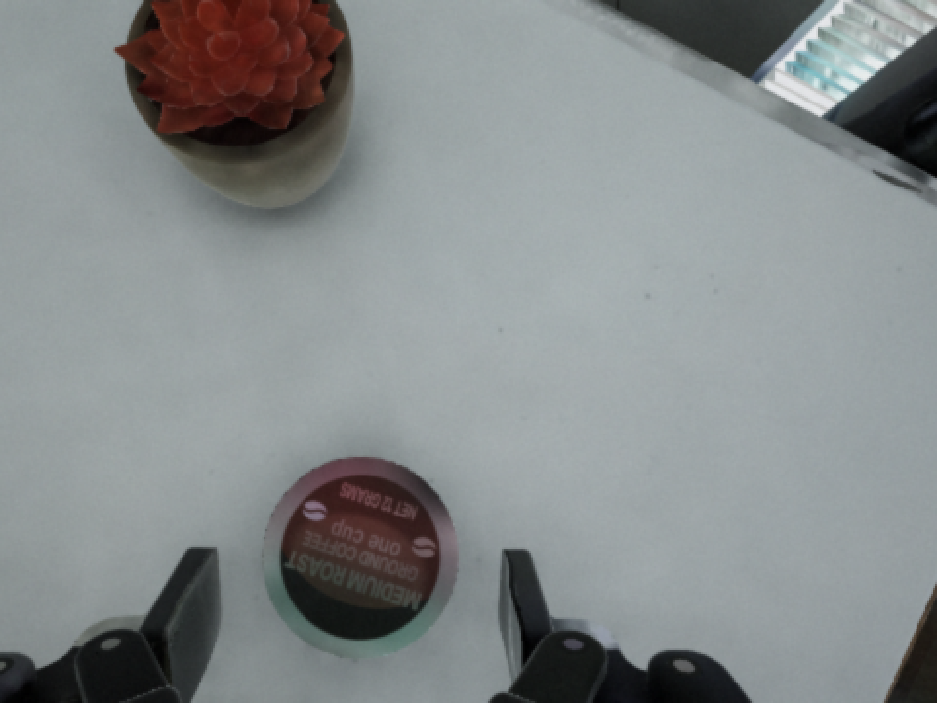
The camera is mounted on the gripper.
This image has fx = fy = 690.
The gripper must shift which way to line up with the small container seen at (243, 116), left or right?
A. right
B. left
B
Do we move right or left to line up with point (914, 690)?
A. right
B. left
A
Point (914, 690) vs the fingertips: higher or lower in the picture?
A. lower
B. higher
A
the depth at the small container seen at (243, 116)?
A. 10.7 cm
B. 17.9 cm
B
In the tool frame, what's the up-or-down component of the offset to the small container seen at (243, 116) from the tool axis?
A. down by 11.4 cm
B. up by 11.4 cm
B
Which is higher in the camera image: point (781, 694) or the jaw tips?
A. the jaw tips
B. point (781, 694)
A
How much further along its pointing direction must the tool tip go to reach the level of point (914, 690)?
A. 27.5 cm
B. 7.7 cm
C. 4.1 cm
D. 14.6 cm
B
